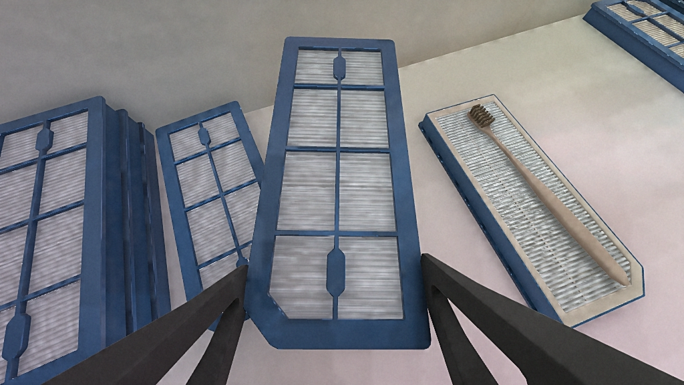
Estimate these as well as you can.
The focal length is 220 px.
How should the jaws travel relative to themselves to get to the long wooden brush located at (614, 274) in cm? -> Right: 19.3 centimeters, down: 3.4 centimeters, forward: 2.3 centimeters
